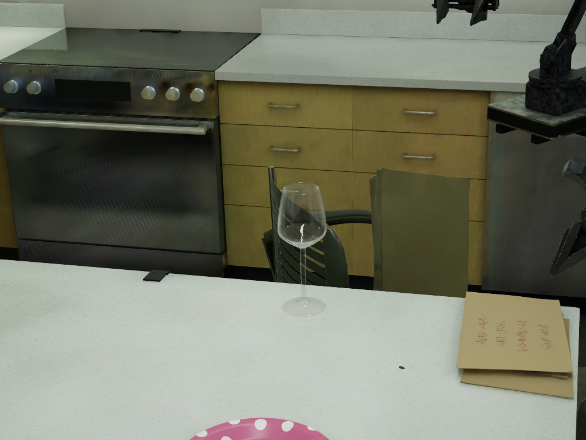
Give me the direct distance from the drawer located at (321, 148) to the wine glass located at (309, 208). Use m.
2.01 m

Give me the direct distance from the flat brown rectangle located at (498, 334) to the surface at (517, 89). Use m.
1.91 m

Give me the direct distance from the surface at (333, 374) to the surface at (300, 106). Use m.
2.17 m

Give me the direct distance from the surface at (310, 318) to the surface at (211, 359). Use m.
0.21 m

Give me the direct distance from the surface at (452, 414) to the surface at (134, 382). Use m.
0.49 m

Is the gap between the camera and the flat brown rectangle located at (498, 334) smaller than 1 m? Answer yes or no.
No

